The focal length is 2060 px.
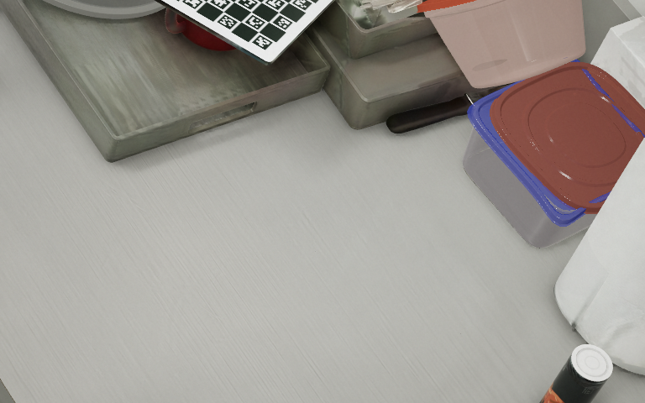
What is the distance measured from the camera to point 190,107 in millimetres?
2047

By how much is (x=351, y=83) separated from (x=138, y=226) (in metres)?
0.281

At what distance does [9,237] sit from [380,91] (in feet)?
1.369

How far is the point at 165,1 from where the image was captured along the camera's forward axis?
1972 millimetres

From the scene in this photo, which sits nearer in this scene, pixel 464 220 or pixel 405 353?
pixel 405 353

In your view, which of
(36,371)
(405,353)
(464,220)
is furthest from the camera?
(464,220)

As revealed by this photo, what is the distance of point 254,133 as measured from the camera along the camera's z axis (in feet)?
6.745

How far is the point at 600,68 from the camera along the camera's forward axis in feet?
7.043

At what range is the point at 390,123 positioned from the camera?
210.1 centimetres

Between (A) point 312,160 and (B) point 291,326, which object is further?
(A) point 312,160

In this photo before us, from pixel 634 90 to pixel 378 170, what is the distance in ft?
0.921

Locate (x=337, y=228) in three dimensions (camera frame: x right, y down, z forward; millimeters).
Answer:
(14, 27, 2009)

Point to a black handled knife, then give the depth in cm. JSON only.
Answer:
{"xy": [438, 112], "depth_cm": 212.6}

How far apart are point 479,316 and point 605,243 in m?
0.149

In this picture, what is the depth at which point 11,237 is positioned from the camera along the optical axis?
1.895 m

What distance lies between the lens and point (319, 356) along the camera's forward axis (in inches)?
75.12

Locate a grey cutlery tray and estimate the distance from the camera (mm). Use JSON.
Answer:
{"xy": [343, 28], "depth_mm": 2085}

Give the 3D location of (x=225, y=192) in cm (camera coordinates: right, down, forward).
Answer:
(-9.4, -0.9, 199.8)

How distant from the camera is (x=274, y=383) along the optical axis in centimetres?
187.5
